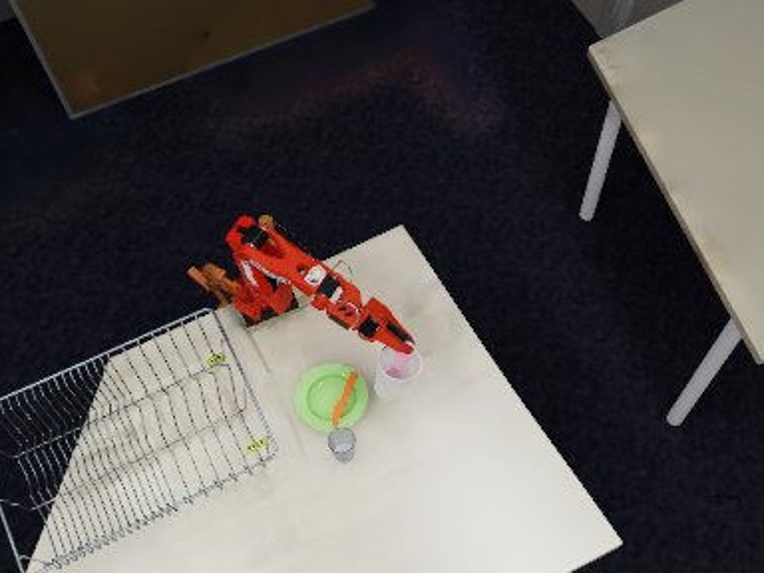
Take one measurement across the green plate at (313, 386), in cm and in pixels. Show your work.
Actual span ≈ 12.6 cm
Opposite edges: (294, 397), (367, 397)
Span in pixels = 367 - 294 = 73 px
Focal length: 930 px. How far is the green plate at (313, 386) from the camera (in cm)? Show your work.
Distance from the camera = focal length * actual span / span in pixels = 930 * 12.6 / 73 = 160.5 cm
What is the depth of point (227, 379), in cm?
165.5
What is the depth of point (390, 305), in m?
1.737
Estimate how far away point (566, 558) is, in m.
1.531
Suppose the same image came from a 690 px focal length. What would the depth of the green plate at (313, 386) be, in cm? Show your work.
Distance from the camera = focal length * actual span / span in pixels = 690 * 12.6 / 73 = 119.1 cm
